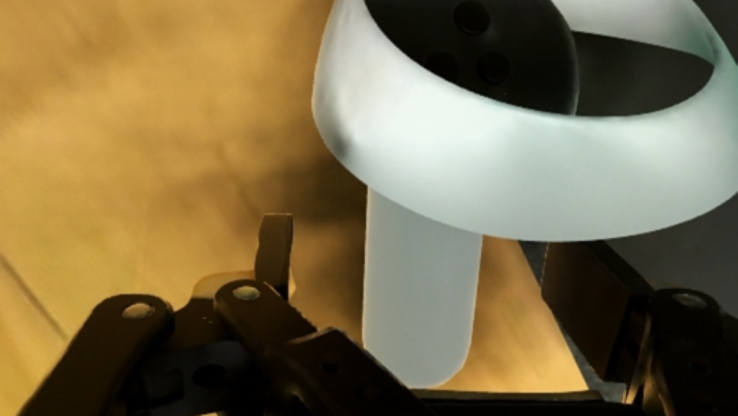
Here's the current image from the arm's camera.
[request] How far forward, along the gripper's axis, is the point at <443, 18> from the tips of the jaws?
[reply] About 0.5 centimetres.
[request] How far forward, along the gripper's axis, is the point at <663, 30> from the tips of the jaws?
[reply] About 1.1 centimetres.
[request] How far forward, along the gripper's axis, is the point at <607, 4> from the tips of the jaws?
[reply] About 1.6 centimetres.
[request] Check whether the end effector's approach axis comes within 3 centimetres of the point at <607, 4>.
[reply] nope
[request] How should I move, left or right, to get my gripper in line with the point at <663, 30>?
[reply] Right, judging by the image.
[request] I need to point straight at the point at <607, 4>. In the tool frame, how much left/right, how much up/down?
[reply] It's 4.7 centimetres right and 5.6 centimetres up in the gripper's frame.
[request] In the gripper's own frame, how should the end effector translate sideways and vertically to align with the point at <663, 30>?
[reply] The alignment correction needed for the point at <663, 30> in the gripper's frame is 5.9 centimetres right and 5.1 centimetres up.
